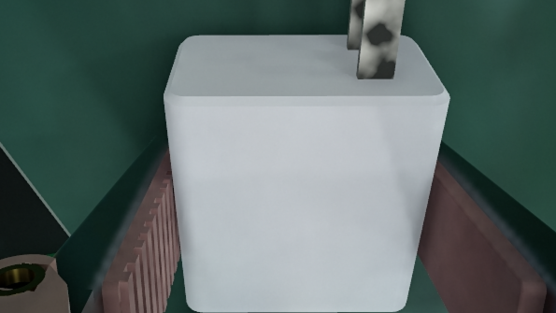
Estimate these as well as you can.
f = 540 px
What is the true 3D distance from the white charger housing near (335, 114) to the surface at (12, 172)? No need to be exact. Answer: about 69cm
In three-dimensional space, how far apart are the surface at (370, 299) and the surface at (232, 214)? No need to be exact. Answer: about 4cm
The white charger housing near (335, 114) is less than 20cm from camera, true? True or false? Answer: true
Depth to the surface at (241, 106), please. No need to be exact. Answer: about 9cm
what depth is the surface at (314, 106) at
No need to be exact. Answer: about 9cm
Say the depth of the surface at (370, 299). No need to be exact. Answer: about 11cm
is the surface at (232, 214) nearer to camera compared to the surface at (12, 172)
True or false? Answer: true
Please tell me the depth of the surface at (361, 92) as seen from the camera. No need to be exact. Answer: about 9cm
